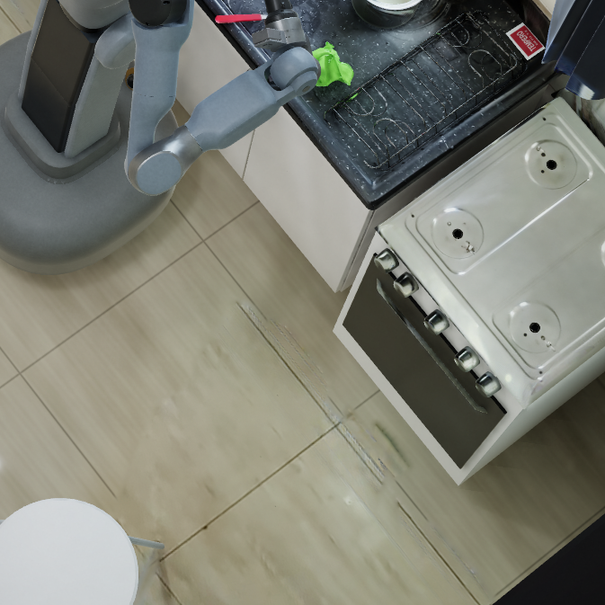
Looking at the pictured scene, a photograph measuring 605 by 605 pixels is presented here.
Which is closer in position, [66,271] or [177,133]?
[177,133]

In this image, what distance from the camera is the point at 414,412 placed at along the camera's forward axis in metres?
5.038

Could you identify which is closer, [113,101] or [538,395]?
[538,395]

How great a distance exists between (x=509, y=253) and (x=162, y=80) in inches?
33.27

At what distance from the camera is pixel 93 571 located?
460.4 cm

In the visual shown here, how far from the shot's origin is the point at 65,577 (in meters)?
4.593

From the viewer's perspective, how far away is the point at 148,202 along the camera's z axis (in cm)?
512.1

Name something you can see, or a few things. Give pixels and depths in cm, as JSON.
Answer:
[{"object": "red seasoning sachet", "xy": [517, 34], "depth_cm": 465.8}]

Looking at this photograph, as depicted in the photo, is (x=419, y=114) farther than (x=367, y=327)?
No

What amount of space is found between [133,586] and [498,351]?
3.127 ft

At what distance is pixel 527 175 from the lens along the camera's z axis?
4.560 meters

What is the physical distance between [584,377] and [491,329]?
563 mm

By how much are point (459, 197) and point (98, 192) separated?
99.4cm

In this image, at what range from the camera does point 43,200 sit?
5.054m

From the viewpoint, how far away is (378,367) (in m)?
5.063

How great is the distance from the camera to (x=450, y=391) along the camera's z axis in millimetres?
4724

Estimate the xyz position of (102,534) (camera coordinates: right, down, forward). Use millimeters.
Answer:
(-440, 509, 4631)

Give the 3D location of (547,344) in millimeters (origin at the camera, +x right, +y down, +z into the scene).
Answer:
(516, 89, 4444)
